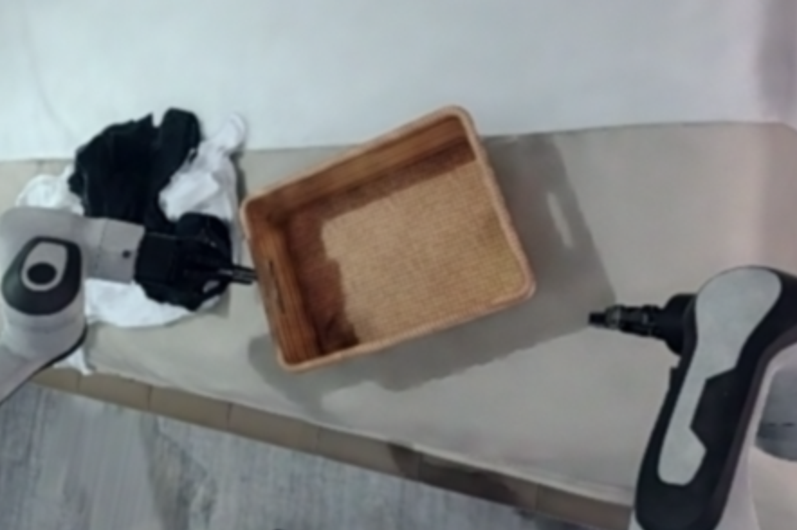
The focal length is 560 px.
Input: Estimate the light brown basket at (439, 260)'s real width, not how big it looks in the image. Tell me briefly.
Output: Roughly 396 mm.
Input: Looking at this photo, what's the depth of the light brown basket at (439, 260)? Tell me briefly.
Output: Around 914 mm.
